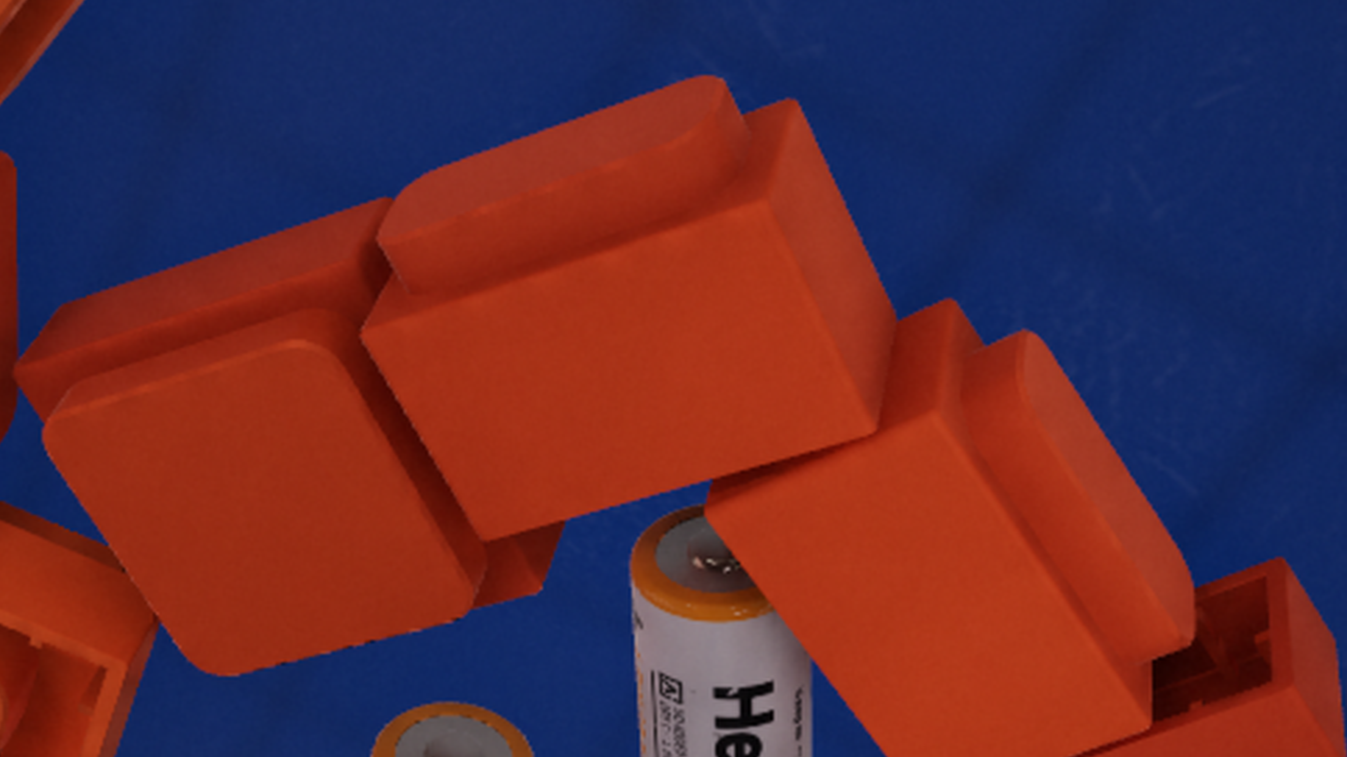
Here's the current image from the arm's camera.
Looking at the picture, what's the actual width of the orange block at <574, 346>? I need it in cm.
3.4
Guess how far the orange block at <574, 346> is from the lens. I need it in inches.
6.0
